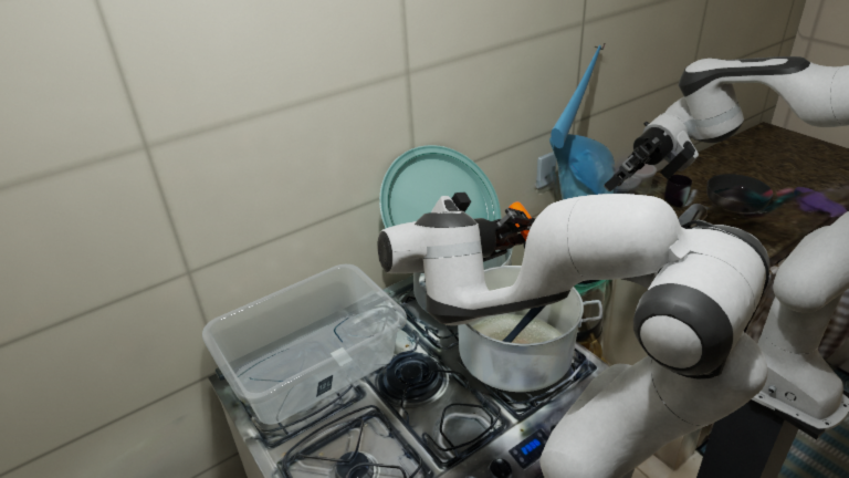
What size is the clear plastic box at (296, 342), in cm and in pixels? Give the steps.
Real size ≈ 39.5 cm
Opposite edges: (227, 380), (387, 294)
Size in the image = √((387 − 227)² + (380 − 294)²) = 182 px
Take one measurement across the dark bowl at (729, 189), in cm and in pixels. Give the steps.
Real size ≈ 21.9 cm
Opposite edges: (706, 188), (771, 198)
Size in the image = √((771 − 706)² + (198 − 188)²) = 66 px
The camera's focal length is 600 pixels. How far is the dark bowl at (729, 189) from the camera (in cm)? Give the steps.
Distance = focal length × real size ÷ size in the image = 600 × 21.9 ÷ 66 = 199.1 cm
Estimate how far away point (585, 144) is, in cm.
176.1
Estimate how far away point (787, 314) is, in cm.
128.6
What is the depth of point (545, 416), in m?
1.30
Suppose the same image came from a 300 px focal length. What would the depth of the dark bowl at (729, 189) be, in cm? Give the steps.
Distance = focal length × real size ÷ size in the image = 300 × 21.9 ÷ 66 = 99.5 cm
